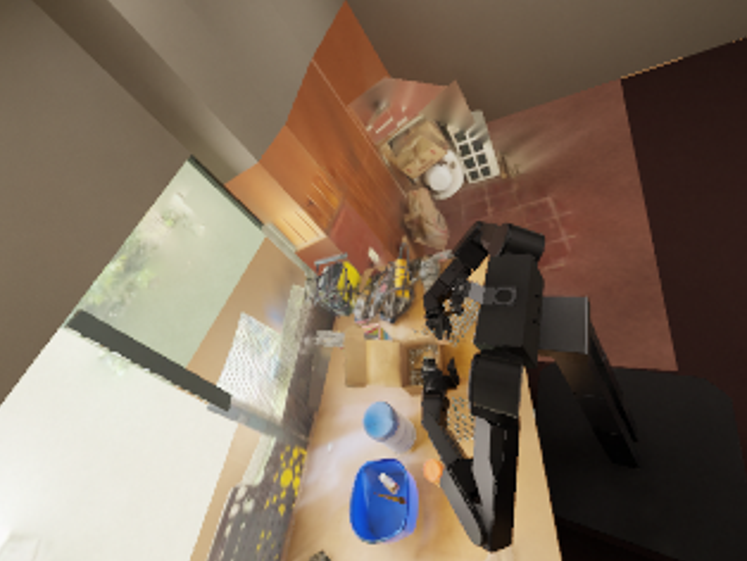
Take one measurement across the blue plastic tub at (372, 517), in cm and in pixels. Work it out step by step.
True size ≈ 23.9 cm
Opposite edges: (350, 501), (418, 501)
Apparent size = 418 − 350 = 68 px
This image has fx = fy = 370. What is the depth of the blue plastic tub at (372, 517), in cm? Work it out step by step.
Depth = focal length × true size ÷ apparent size = 370 × 23.9 ÷ 68 = 130.0 cm
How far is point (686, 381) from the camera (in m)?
1.403
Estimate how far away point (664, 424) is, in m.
1.364
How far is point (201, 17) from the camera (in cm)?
154.4
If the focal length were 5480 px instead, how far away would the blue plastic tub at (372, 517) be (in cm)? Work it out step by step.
Depth = focal length × true size ÷ apparent size = 5480 × 23.9 ÷ 68 = 1926.1 cm
